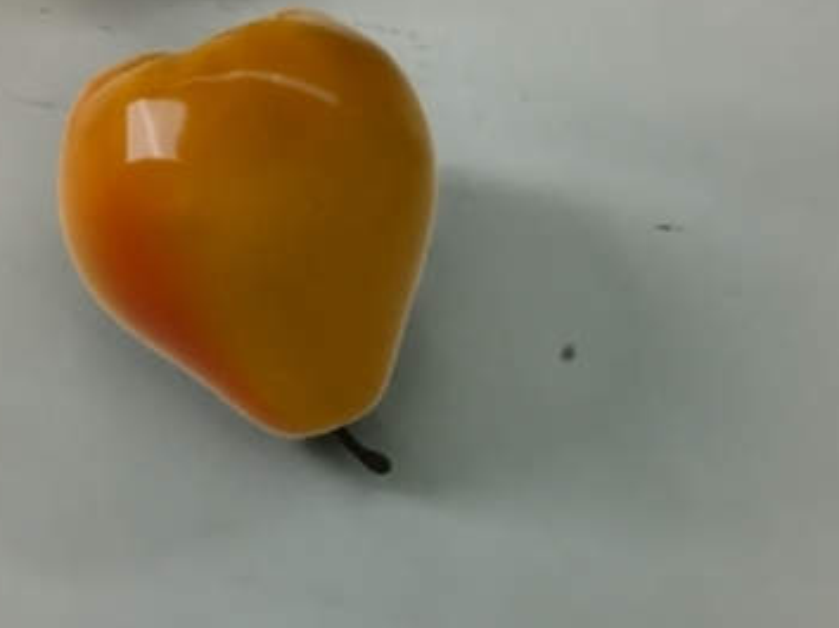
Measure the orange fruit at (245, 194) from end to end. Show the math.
True span: about 8.1 cm
Opposite edges: (211, 390), (277, 12)
Apparent span = sqrt((277 - 211)^2 + (390 - 12)^2) = 384 px
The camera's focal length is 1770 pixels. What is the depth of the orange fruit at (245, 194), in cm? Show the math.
Depth = focal length * true span / apparent span = 1770 * 8.1 / 384 = 37.3 cm
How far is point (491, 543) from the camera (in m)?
0.397
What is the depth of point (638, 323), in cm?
42.8
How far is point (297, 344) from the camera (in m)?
0.365
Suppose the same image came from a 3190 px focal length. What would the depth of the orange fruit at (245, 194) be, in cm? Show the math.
Depth = focal length * true span / apparent span = 3190 * 8.1 / 384 = 67.3 cm
